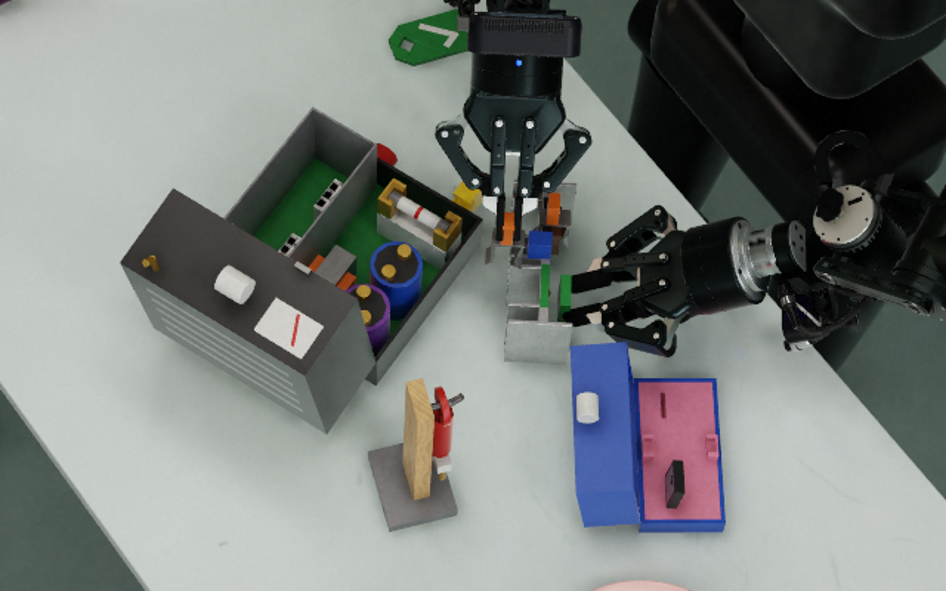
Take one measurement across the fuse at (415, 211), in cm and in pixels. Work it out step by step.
Actual size ≈ 6.1 cm
Opposite edges: (388, 195), (447, 230)
Apparent size = √((447 - 388)² + (230 - 195)²) = 69 px
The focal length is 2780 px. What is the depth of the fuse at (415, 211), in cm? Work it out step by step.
Depth = focal length · actual size / apparent size = 2780 · 6.1 / 69 = 245.8 cm
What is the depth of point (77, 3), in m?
2.578
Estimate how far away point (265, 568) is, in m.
2.328
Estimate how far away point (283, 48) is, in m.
2.564
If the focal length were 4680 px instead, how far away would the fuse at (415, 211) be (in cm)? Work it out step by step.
Depth = focal length · actual size / apparent size = 4680 · 6.1 / 69 = 413.7 cm
